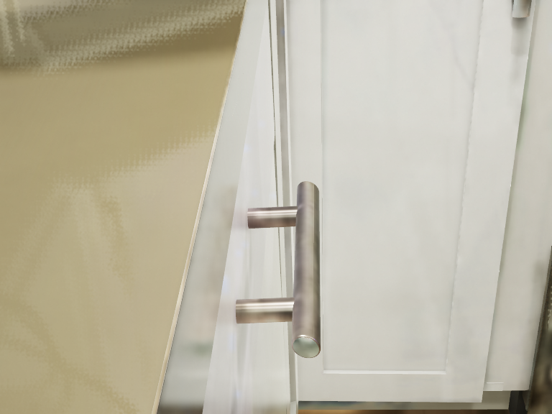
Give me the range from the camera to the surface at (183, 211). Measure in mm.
I'd say 196 mm.
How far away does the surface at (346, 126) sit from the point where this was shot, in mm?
Looks like 1007 mm.
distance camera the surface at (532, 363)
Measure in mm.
It's 1223 mm away.
